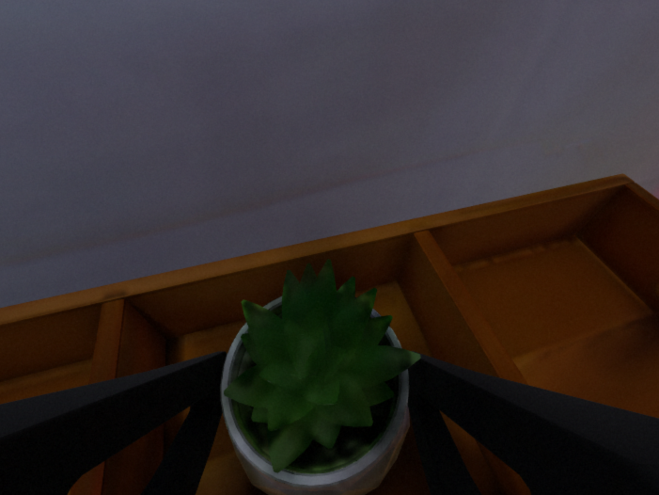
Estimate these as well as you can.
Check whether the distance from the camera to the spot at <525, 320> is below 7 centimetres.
No.
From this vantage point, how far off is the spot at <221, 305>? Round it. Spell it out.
Fourteen centimetres.
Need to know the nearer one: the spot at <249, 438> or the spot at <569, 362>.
The spot at <249, 438>.
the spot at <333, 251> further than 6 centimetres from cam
Yes.
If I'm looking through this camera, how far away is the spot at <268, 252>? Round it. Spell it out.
Thirteen centimetres.
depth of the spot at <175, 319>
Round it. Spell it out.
Fourteen centimetres.
